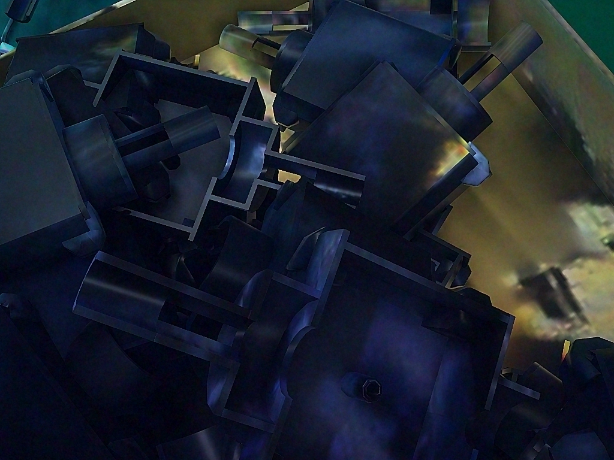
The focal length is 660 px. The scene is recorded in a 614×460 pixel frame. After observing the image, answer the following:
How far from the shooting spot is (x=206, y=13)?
1.030ft

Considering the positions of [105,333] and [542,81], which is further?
[542,81]

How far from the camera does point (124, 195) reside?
222 millimetres

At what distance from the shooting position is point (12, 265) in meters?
0.198

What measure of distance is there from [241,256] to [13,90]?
93 mm

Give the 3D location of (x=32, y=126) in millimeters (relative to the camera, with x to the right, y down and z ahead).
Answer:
(-86, -33, 206)

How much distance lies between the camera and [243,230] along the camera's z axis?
19.6 cm

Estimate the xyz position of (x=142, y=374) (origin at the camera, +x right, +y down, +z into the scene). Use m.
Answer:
(-0.046, 0.040, 0.184)

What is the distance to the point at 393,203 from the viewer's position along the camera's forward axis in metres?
0.248

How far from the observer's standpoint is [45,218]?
197 millimetres

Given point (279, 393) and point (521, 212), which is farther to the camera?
point (521, 212)

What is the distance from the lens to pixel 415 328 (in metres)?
0.186

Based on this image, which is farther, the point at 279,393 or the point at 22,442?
the point at 22,442

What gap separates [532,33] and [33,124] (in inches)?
7.26

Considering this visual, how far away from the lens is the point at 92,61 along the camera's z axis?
260mm

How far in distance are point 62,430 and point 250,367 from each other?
2.13 inches

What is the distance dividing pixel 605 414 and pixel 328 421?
0.072 m

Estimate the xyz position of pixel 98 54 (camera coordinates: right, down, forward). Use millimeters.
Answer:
(-83, -70, 263)

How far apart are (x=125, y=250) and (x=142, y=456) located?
6.8 cm

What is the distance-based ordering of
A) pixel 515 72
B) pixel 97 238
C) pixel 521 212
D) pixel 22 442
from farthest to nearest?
pixel 515 72, pixel 521 212, pixel 97 238, pixel 22 442

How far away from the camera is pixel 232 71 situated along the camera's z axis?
1.081ft

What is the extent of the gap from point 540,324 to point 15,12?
0.931 ft

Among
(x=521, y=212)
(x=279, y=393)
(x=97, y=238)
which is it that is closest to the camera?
(x=279, y=393)
